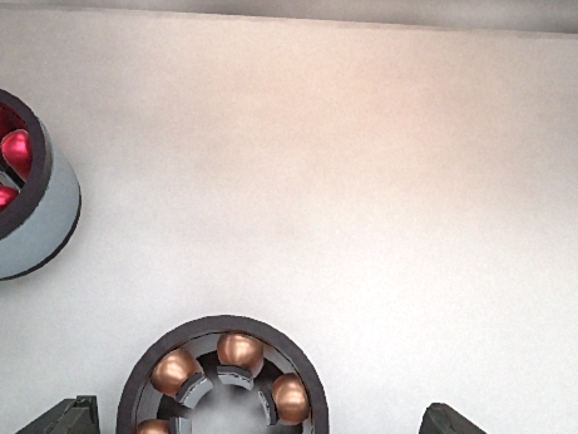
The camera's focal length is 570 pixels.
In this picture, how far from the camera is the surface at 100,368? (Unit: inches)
about 4.6 inches
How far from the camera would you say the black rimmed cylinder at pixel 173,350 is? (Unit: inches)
about 3.8 inches
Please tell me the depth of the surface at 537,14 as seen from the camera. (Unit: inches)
about 5.8 inches
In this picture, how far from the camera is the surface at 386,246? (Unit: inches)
about 5.1 inches
